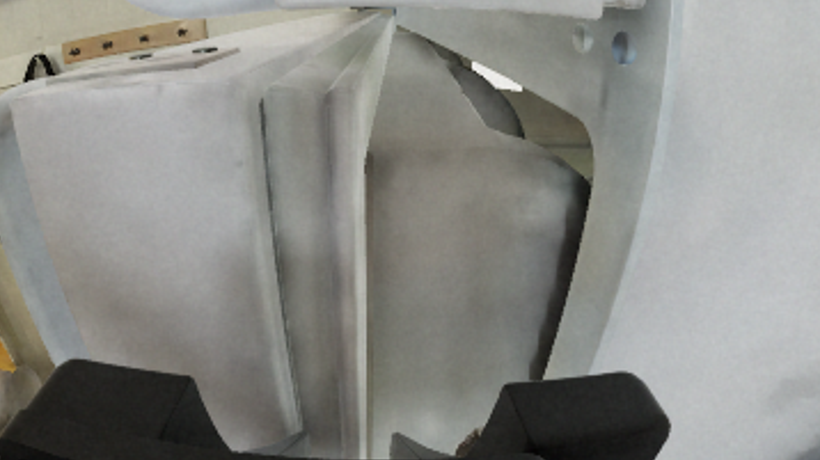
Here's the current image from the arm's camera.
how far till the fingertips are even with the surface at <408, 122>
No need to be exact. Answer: approximately 0.07 metres
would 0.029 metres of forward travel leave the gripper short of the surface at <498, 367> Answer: yes
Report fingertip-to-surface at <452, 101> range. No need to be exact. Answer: approximately 0.15 metres
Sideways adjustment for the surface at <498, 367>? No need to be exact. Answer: right by 0.06 metres
